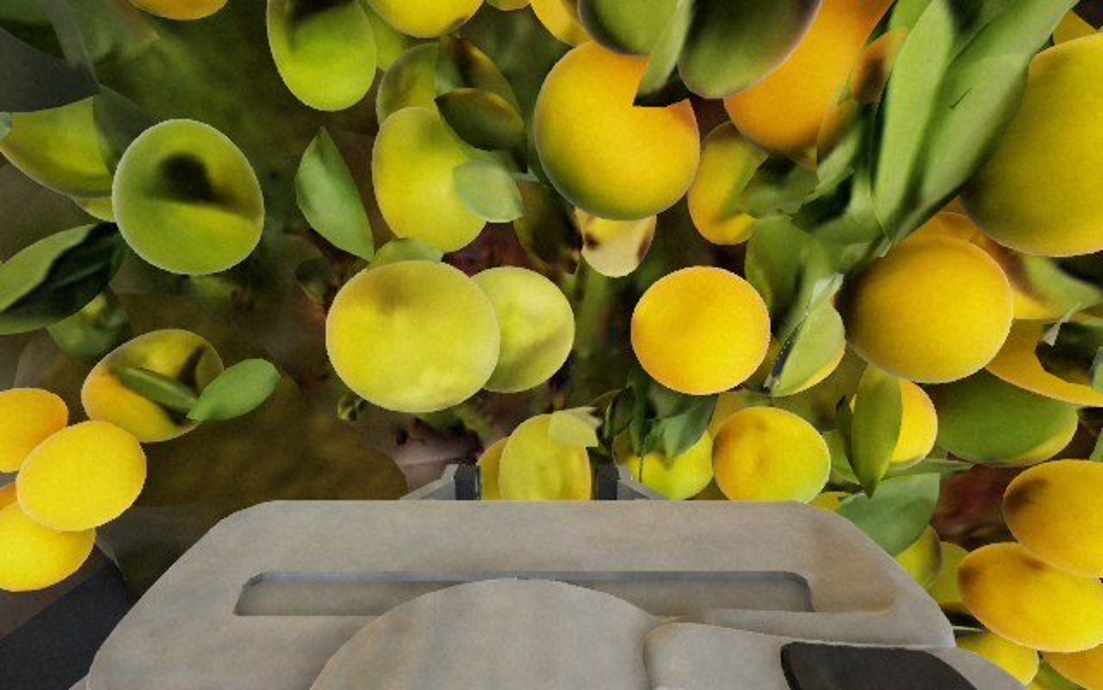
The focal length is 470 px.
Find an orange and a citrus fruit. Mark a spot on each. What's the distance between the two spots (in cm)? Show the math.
Orange: at (716, 349), depth ≈ 16.8 cm
Citrus fruit: at (178, 187), depth ≈ 18.5 cm
Gap across the image ≈ 21.5 cm
Depth gap = 18.5 - 16.8 = 1.7 cm
Straight-line distance = √(gap across the image² + depth gap²) = √(21.5² + 1.7²) = 21.6 cm
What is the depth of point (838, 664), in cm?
7.9
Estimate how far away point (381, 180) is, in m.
0.19
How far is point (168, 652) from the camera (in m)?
0.10
